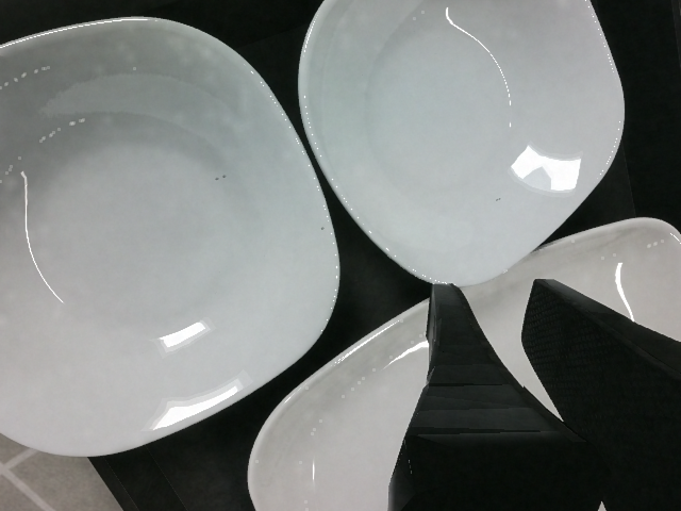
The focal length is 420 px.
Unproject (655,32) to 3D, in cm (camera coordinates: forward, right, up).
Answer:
(18.5, 13.9, 9.8)

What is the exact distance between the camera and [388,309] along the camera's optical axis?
0.19m

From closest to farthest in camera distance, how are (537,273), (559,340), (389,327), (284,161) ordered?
1. (559,340)
2. (284,161)
3. (389,327)
4. (537,273)

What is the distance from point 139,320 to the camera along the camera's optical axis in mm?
158

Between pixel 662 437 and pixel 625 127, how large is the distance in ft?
0.62

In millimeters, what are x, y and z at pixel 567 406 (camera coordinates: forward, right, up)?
(104, 56, -37)

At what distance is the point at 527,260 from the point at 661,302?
0.311ft

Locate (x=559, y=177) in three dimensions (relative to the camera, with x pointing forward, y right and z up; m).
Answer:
(0.182, 0.094, 0.034)

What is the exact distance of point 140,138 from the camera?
0.482 ft

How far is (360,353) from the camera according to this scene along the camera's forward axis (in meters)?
0.17

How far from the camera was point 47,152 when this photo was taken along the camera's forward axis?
0.451ft

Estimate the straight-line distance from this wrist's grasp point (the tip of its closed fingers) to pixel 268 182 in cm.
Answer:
8.6

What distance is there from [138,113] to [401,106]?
0.10 metres

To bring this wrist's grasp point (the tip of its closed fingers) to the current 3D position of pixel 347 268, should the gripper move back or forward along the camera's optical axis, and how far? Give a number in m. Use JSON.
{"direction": "forward", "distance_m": 0.062}

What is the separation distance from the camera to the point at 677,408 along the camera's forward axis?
0.231 feet

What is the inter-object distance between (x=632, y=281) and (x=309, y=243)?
174 mm

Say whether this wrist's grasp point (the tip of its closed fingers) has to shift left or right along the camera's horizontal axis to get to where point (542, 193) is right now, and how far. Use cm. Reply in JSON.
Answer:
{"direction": "right", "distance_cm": 4.4}

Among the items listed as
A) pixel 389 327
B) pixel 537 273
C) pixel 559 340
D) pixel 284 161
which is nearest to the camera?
pixel 559 340

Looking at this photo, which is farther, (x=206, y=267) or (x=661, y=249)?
(x=661, y=249)

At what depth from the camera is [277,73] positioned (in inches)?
6.34

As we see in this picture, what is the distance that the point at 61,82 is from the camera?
12.5 centimetres

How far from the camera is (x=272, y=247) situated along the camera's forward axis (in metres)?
0.16

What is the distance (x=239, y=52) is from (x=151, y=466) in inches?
6.56

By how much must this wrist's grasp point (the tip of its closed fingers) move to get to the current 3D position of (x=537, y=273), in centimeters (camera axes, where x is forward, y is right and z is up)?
(7.8, 5.1, 0.7)

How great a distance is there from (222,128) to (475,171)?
11.1 cm

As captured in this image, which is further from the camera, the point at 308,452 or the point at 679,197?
the point at 679,197

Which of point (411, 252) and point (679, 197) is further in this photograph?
point (679, 197)
